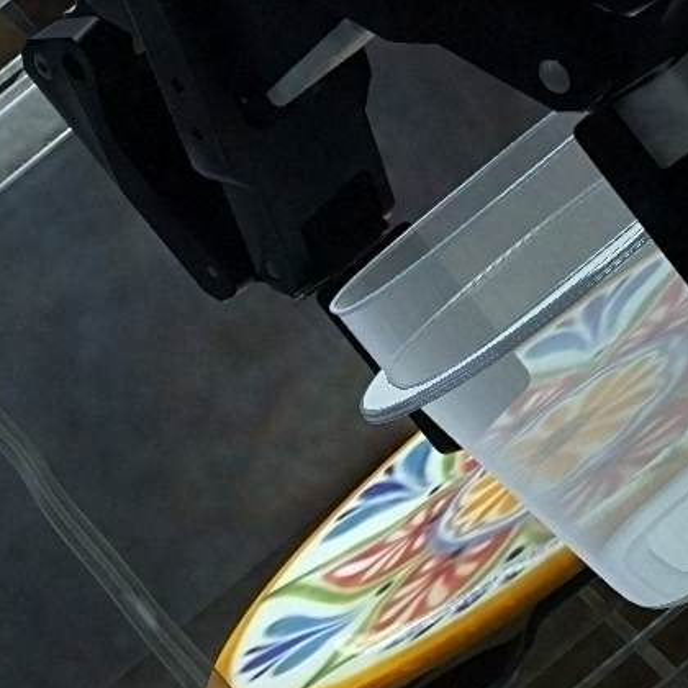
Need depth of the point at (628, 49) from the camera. Its depth is about 18.1 centimetres.
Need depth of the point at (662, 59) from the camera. Its depth is about 17.9 centimetres.
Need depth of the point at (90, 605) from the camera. Its depth is about 59.2 centimetres.
